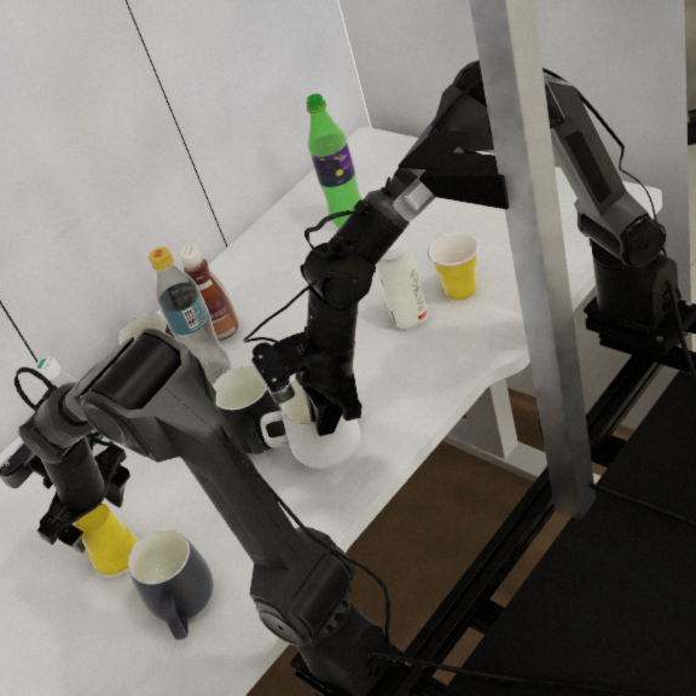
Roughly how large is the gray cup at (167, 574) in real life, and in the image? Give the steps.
True span ≈ 11.4 cm
Edge pixels: (136, 543), (202, 610)
Span in pixels = √((202 − 136)² + (610 − 543)²) = 94 px
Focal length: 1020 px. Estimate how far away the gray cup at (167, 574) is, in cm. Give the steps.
Depth = focal length × true span ÷ span in pixels = 1020 × 11.4 ÷ 94 = 123.7 cm
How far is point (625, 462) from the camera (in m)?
1.21
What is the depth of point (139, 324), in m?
1.59
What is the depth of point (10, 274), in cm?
150.1
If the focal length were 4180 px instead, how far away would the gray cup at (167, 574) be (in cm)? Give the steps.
Depth = focal length × true span ÷ span in pixels = 4180 × 11.4 ÷ 94 = 506.9 cm
